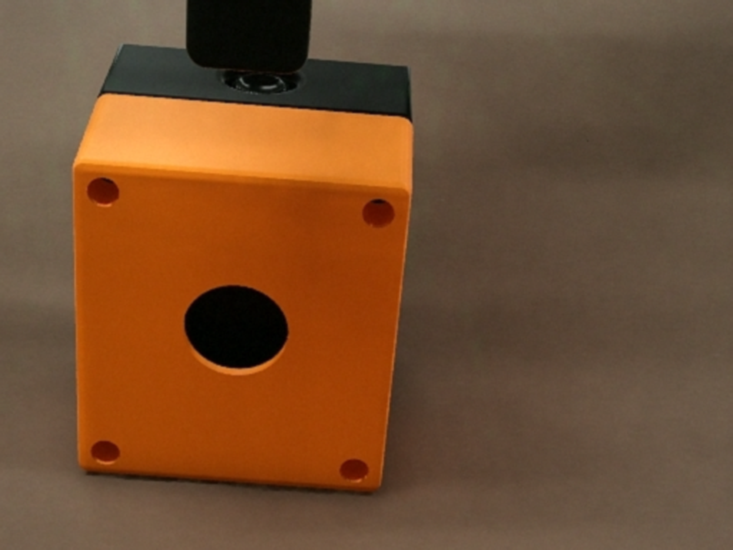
For the point at (294, 294) and the point at (683, 224), whose distance to the camera is larger?
The point at (683, 224).
what depth is the point at (122, 370) at
A rough figure will do.
13 in.
Please identify which of the orange button box @ (215, 202) and the point at (453, 2) is nearest the camera.
The orange button box @ (215, 202).
How far from the camera would you say the point at (403, 224) is? A rough figure will do.
12 in.
I want to know how far the point at (553, 344) is from the camera. A rough figure will do.
16 in.
The orange button box @ (215, 202) and the point at (683, 224): distance? A rough figure will do.
8 in.
